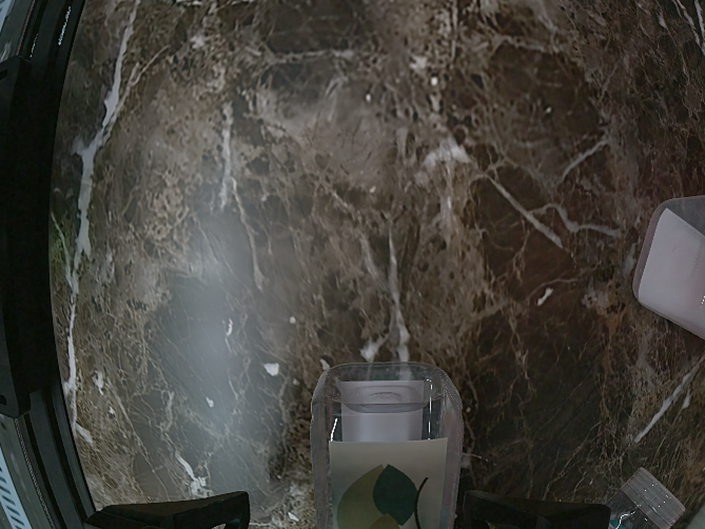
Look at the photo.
**Is the spot at pixel (119, 260) nearer the camera than the clear plastic bottle at (397, 515), or is it the reverse?**
The clear plastic bottle at (397, 515).

**What's the camera depth reading for the spot at pixel (565, 294)?**
5.9 in.

**Estimate, in the real 3D scene, the distance from the spot at pixel (94, 161) to the clear plastic bottle at (397, 515).**
8.0 in.

**How far is the spot at pixel (457, 84) to the spot at pixel (422, 338)?**
4.3 in.

